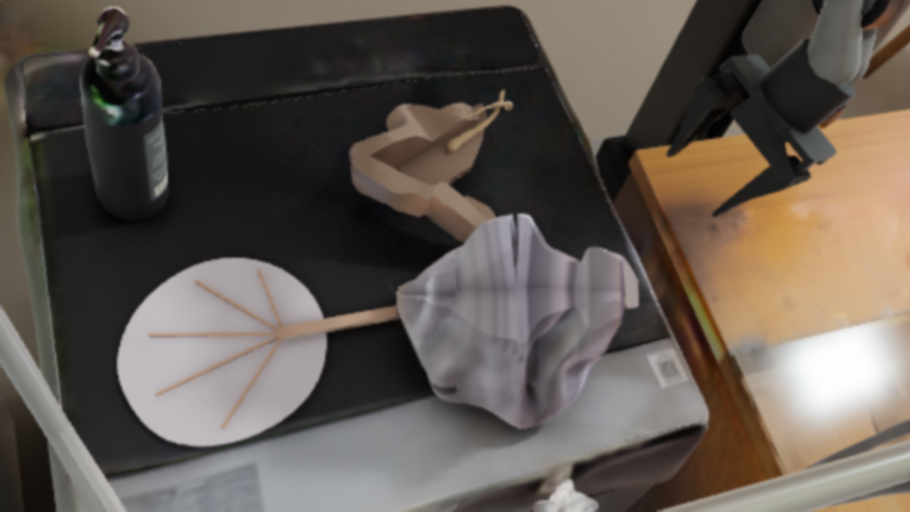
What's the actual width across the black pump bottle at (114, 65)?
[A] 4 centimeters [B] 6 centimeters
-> [B]
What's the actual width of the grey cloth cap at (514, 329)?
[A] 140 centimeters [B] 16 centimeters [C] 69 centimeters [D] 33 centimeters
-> [B]
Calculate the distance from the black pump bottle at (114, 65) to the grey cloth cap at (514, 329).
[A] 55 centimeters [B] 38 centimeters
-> [B]
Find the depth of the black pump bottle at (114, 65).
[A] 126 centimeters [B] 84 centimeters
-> [B]
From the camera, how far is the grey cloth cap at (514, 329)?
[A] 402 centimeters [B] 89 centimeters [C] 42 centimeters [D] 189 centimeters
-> [B]
